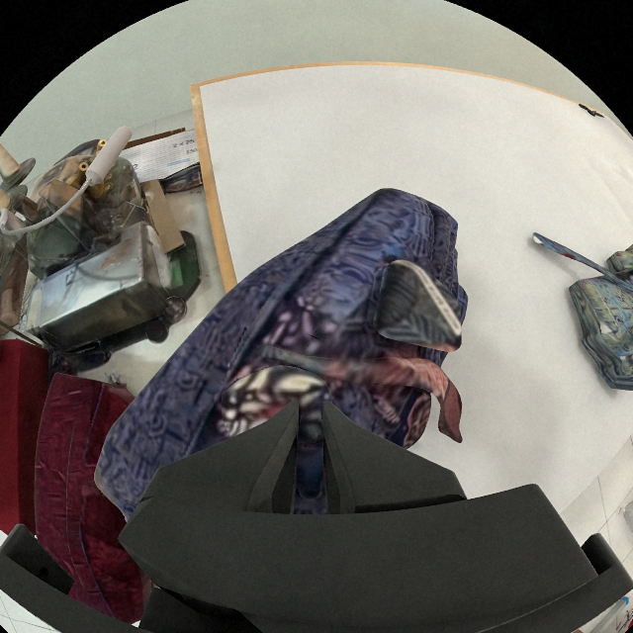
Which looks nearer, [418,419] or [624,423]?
[418,419]

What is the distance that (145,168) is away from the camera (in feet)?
1.677

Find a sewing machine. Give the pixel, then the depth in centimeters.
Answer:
(100, 264), 31.7 centimeters

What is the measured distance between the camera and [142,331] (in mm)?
374

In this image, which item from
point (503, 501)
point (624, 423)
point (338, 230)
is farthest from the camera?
point (624, 423)

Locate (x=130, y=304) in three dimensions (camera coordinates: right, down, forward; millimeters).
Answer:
(-229, -15, 326)

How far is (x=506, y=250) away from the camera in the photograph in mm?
335

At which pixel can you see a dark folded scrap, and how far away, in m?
(185, 180), 0.498 m

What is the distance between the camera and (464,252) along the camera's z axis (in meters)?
0.328

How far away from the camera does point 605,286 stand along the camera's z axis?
0.902 feet

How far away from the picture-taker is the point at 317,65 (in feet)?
1.893

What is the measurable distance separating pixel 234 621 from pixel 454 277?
23.0 cm

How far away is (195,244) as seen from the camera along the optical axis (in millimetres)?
438

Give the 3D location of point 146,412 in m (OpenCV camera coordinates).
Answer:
(-0.091, 0.052, 0.140)

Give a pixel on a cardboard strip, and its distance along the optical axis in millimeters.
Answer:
[171, 231], 429 millimeters

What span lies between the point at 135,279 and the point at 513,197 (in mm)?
542

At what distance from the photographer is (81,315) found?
0.977 ft

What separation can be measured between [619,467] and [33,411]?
2107 mm

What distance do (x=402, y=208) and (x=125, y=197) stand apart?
0.390m

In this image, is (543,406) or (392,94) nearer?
(543,406)
